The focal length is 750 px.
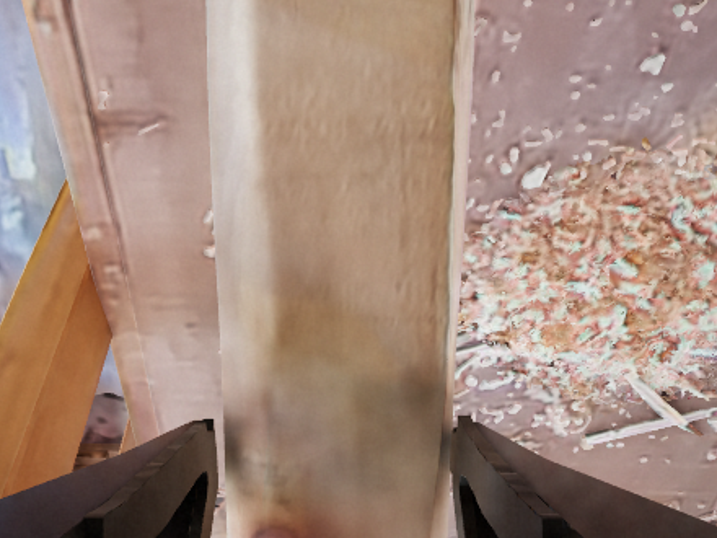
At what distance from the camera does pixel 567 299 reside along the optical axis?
0.362 meters

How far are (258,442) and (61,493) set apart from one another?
49mm

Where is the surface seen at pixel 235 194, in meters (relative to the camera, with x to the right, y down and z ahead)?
(-0.021, -0.013, 0.131)

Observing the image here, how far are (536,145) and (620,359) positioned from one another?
12.9 centimetres

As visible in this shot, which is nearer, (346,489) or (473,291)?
(346,489)

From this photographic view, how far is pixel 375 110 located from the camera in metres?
0.121

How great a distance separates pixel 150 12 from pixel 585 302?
0.228m

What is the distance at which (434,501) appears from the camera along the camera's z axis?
0.150m

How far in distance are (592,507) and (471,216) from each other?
253mm

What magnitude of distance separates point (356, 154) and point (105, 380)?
36.14 inches

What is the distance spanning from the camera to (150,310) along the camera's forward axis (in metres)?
0.378

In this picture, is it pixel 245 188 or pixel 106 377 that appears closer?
pixel 245 188

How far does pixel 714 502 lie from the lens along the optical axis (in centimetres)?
48.3

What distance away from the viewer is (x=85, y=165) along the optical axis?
33.2 cm

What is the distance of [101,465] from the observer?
0.379ft

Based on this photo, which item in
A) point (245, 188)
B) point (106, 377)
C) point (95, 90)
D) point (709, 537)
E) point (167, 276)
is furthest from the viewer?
point (106, 377)

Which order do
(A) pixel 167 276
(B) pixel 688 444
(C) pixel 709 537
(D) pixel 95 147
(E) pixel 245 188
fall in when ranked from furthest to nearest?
(B) pixel 688 444, (A) pixel 167 276, (D) pixel 95 147, (E) pixel 245 188, (C) pixel 709 537

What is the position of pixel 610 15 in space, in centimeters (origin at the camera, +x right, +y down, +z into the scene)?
(9.4, -9.5, 28.4)

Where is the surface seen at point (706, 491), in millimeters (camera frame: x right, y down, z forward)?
(219, 140, 476)

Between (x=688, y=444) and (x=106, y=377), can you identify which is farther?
(x=106, y=377)

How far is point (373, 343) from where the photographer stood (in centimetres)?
13.6

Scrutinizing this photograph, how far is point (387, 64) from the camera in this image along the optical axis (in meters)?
0.118
